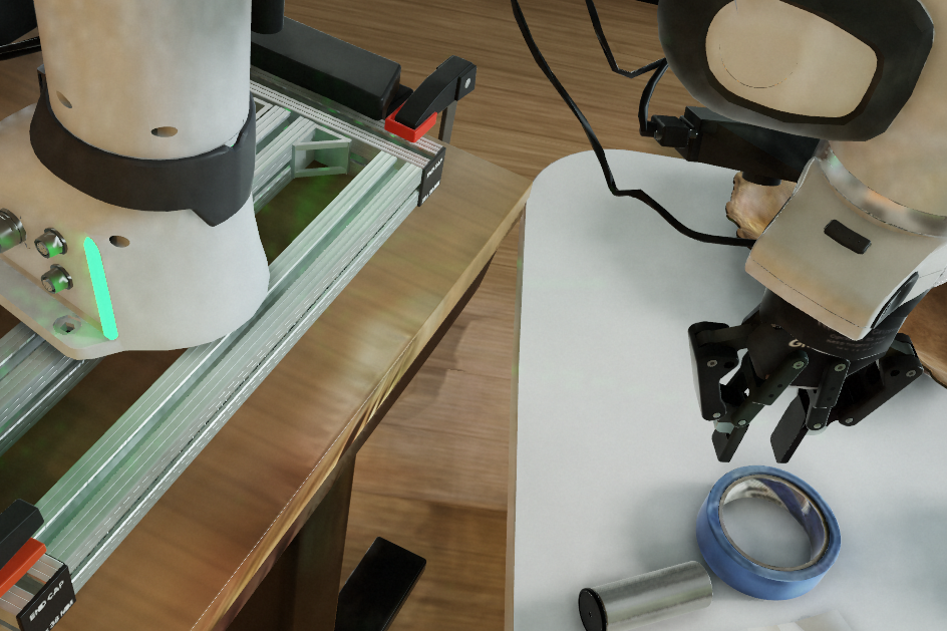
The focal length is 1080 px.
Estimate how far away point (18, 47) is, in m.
0.714
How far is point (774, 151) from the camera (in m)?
0.562
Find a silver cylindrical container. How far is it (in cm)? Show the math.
Pixel: (671, 599)
Opposite edges: (580, 616), (711, 584)
Size in the image = sqrt((711 - 580)^2 + (616 - 584)^2) = 135 px
Actual size: about 8.7 cm
Distance = focal length * actual size / size in the image = 1080 * 8.7 / 135 = 69.6 cm
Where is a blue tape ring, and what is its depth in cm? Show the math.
Pixel: (713, 532)
Opposite edges: (708, 494), (825, 572)
Size in the image = sqrt((825 - 708)^2 + (572 - 494)^2) = 141 px
Actual size: about 9.4 cm
Distance = focal length * actual size / size in the image = 1080 * 9.4 / 141 = 72.0 cm
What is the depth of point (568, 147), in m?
2.235
